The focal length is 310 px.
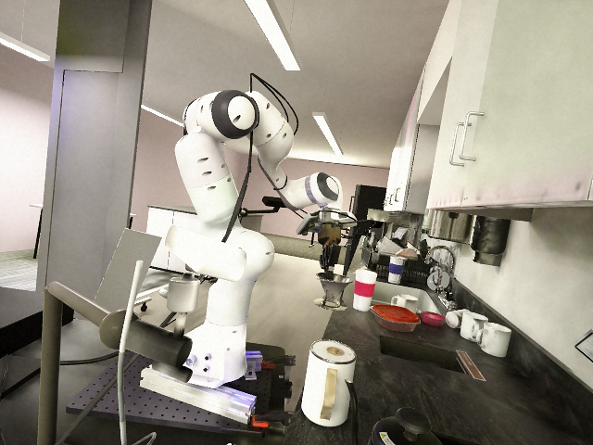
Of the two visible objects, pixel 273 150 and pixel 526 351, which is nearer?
pixel 273 150

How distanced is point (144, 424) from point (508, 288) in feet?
4.068

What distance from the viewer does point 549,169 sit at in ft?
1.242

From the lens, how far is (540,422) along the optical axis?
700mm

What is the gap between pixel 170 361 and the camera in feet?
0.963

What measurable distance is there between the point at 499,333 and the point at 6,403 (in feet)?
4.438

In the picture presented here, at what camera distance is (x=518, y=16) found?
0.557 meters

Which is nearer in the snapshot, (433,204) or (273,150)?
(273,150)

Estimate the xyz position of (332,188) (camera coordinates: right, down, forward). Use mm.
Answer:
(112, -106, 975)

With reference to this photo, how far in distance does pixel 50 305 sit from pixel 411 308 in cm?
116.4

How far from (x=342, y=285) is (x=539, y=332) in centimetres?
61.8

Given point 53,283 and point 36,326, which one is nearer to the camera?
point 53,283

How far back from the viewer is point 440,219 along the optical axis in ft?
5.460

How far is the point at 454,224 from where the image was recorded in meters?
1.653

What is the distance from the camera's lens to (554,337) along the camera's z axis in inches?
33.56

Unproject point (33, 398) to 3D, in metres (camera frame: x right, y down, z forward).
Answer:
(-0.608, 0.407, 0.719)

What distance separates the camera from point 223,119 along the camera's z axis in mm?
644
